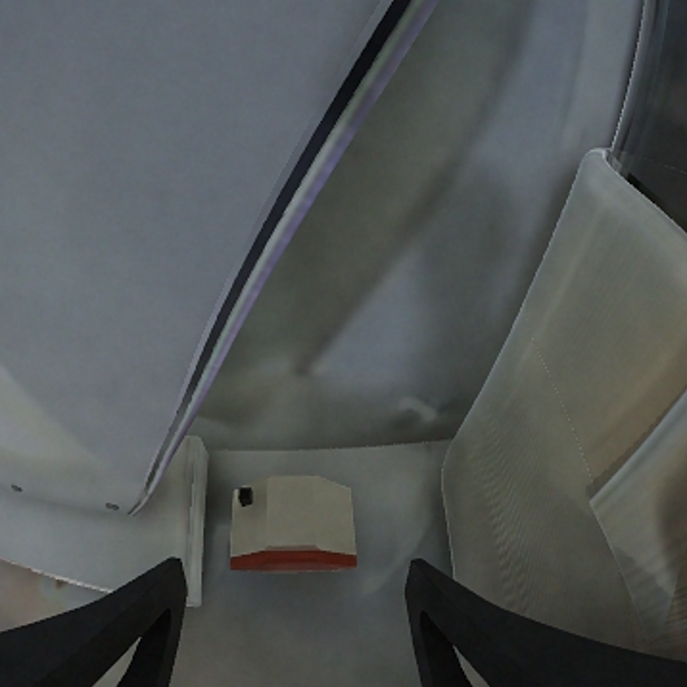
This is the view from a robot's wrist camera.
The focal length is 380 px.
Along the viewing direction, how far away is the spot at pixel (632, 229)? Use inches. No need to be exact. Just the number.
2
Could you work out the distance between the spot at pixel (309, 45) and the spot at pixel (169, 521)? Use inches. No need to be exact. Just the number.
6
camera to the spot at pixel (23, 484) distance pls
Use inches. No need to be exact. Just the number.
4
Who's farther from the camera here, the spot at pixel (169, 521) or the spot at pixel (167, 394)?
spot at pixel (169, 521)
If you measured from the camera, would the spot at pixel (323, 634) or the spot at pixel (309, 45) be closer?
spot at pixel (309, 45)
